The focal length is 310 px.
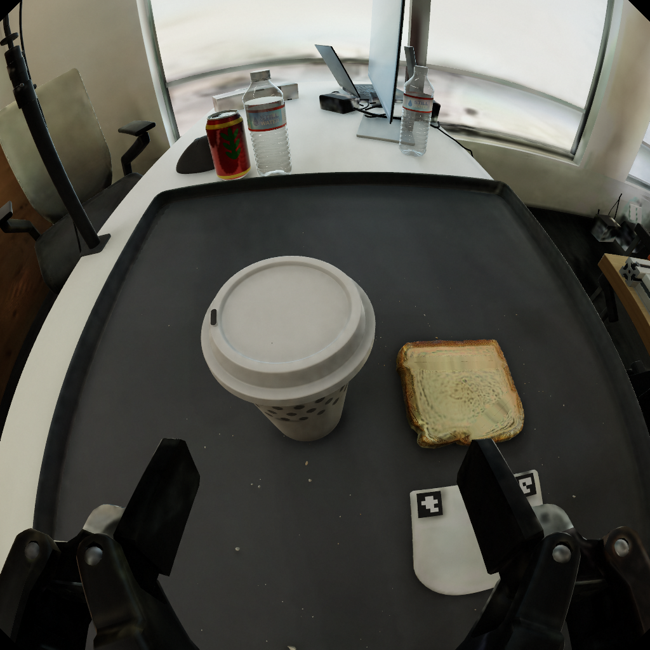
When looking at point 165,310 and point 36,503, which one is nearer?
point 36,503

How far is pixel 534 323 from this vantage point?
0.951 feet

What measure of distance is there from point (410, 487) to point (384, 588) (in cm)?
8.1

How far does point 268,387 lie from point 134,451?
0.187 metres

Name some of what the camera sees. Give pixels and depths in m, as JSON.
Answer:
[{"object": "bread slice", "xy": [457, 400], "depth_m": 0.234}, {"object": "red soda can", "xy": [232, 167], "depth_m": 0.467}, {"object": "clear water bottle", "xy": [412, 127], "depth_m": 0.490}]

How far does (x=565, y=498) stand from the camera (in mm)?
178

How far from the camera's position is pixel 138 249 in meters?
0.386

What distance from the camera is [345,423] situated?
0.237 m

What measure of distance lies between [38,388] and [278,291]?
0.356m

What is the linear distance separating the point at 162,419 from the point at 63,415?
0.122 meters

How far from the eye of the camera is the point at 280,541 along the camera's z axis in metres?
0.182

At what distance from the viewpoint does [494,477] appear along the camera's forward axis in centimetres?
6.5

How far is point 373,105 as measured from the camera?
80.0 centimetres

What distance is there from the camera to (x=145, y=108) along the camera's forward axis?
1188mm

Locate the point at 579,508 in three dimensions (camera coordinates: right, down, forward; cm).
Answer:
(22.6, 16.2, 17.0)

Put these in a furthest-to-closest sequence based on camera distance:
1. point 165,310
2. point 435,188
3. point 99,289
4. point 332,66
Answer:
point 332,66, point 435,188, point 99,289, point 165,310

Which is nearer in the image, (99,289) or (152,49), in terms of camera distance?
(99,289)

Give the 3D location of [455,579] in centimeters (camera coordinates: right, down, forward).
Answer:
(9.5, 18.5, 15.5)
